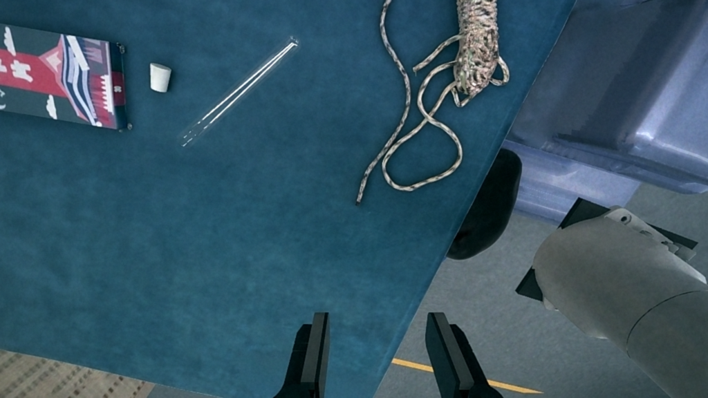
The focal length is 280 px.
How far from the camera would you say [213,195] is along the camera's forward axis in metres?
0.385

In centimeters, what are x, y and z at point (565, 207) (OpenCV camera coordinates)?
(58.0, 2.4, 75.9)

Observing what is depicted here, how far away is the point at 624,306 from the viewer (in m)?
0.301

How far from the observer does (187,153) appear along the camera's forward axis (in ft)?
1.195

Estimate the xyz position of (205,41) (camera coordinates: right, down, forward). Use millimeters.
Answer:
(-171, -182, 319)

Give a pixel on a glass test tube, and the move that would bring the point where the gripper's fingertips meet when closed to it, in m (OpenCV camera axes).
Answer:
(224, 101), offset (-0.164, -0.179, 0.189)

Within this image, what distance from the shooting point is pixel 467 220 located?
2.065 ft

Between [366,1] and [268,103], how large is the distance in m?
0.161

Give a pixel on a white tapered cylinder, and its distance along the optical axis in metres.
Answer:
(157, 83), 0.319 metres

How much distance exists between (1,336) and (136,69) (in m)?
0.537

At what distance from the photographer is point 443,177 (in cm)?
37.8

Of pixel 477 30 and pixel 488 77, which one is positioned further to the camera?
pixel 488 77

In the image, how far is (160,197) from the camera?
1.264 ft

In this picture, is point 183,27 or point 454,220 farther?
point 454,220

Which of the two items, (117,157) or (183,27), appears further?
(117,157)

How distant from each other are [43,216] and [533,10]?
0.691 metres

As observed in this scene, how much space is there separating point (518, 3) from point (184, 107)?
409mm

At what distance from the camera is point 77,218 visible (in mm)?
396

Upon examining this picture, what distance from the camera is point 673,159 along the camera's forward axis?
34.6 cm
